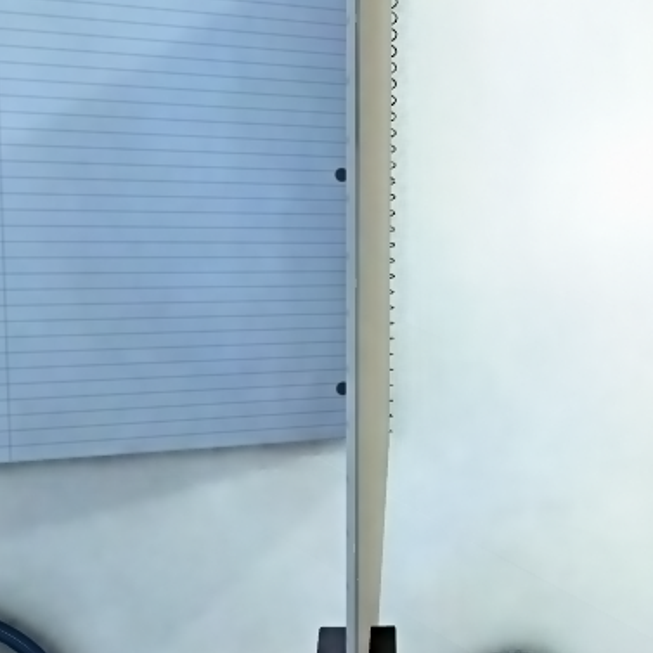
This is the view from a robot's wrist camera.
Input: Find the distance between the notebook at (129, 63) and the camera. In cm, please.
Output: ~23.8cm
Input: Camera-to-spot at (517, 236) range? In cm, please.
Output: ~27.6cm
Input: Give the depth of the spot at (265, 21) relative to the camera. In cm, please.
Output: ~24.0cm
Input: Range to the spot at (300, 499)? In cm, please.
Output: ~28.8cm
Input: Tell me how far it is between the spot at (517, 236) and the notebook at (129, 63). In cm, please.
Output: ~21.0cm
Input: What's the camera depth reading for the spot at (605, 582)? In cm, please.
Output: ~31.7cm
